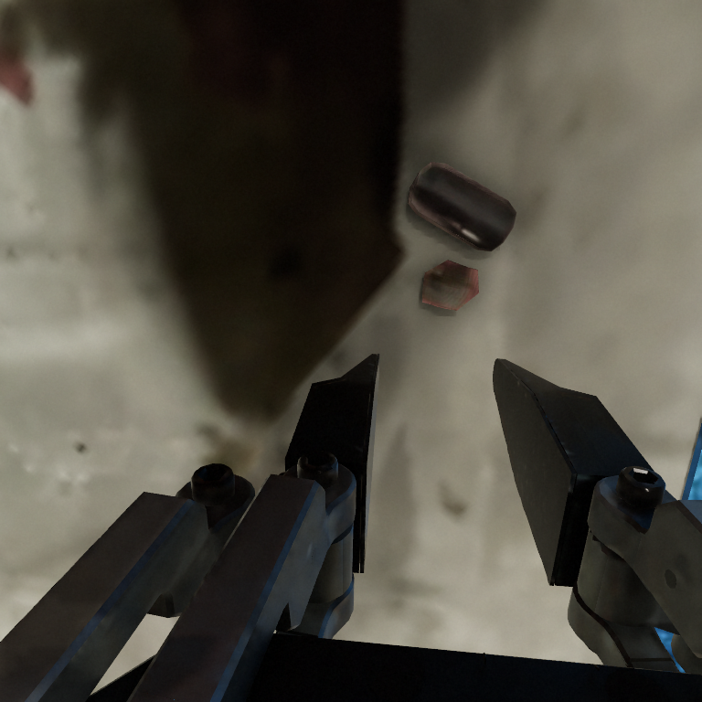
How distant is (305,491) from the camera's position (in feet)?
0.184

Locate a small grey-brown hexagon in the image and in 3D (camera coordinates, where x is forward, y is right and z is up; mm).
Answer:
[447,292], at (210, 38, 23)

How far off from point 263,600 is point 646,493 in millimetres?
48

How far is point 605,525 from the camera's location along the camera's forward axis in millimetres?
66

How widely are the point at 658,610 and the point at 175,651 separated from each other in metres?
0.060

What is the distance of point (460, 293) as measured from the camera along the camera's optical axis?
0.211 metres

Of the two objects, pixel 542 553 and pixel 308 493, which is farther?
pixel 542 553

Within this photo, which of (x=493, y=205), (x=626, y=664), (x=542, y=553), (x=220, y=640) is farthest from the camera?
(x=493, y=205)

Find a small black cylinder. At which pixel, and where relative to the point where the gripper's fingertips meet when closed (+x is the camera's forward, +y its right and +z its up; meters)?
[458, 211], offset (0.061, 0.018, 0.055)

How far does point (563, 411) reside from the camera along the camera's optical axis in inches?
3.58

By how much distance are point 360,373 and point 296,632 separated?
0.175 feet

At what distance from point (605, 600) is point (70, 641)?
62mm

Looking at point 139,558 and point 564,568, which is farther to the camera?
point 564,568

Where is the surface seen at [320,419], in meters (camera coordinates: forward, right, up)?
(0.088, -0.005, -0.011)

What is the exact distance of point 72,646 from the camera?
3.9cm

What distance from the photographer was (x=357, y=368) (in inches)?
4.49

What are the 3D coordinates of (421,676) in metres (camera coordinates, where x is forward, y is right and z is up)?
(0.043, 0.006, -0.027)

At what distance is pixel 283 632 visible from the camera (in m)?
0.068

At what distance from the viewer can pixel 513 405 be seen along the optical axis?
110 mm
